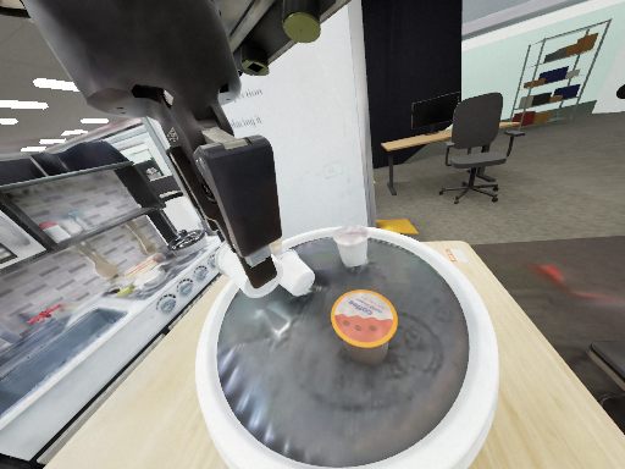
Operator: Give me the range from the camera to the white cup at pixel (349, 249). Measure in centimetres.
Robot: About 24.3 cm.
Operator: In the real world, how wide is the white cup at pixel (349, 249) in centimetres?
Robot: About 4.1 cm.
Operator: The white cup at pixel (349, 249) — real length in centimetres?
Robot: About 6.0 cm.
